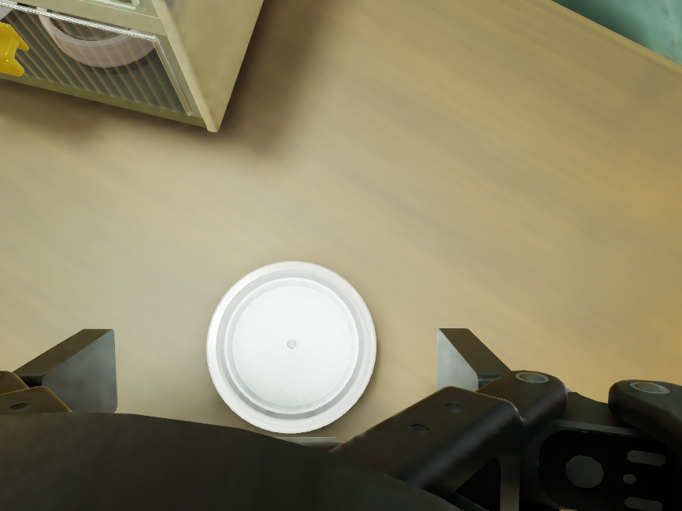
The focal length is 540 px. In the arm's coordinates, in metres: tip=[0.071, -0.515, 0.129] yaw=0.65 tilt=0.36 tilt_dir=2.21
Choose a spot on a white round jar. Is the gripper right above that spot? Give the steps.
White round jar: at (265, 339)
Going straight down, the gripper lands at: (293, 367)
Error right in the image ≈ -0.012 m
Error up in the image ≈ 0.011 m
Image right, in the arm's axes = (cos(yaw), sin(yaw)) = (cos(0.65), sin(0.65)) = (0.796, 0.605)
Image up, in the arm's axes = (-sin(yaw), cos(yaw)) = (-0.605, 0.796)
Move = error right × image right + error up × image up = -0.012 × (0.796, 0.605) + 0.011 × (-0.605, 0.796) = (-0.016, 0.001) m
New position = tip + move = (0.071, -0.515) + (-0.016, 0.001) = (0.055, -0.514) m
Distance to move = √((-0.016)² + 0.001²) = 0.016 m
Lined up (within 0.02 m)? 0.016 < 0.02, so yes
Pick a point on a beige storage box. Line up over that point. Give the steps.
Beige storage box: at (188, 1)
Going straight down, the gripper lands at: (293, 367)
Error right in the image ≈ -0.037 m
Error up in the image ≈ 0.127 m
Image right, in the arm's axes = (cos(yaw), sin(yaw)) = (cos(0.65), sin(0.65)) = (0.796, 0.605)
Image up, in the arm's axes = (-sin(yaw), cos(yaw)) = (-0.605, 0.796)
Move = error right × image right + error up × image up = -0.037 × (0.796, 0.605) + 0.127 × (-0.605, 0.796) = (-0.106, 0.079) m
New position = tip + move = (0.071, -0.515) + (-0.106, 0.079) = (-0.035, -0.436) m
Distance to move = √((-0.106)² + 0.079²) = 0.132 m
Lined up already (within 0.02 m)? 0.132 ≥ 0.02, so no
